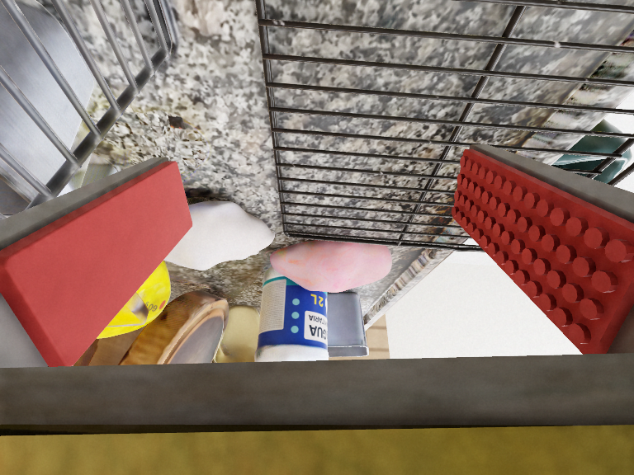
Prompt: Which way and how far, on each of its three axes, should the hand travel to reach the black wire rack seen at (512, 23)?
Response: 0.114 m to the right, 0.059 m up, 0.118 m forward

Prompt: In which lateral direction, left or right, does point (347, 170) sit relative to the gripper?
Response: right

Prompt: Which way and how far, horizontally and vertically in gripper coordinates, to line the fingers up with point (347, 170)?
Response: 0.027 m to the right, 0.048 m down

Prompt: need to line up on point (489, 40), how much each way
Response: 0.104 m to the right, 0.051 m up

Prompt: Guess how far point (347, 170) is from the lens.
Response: ~0.293 m

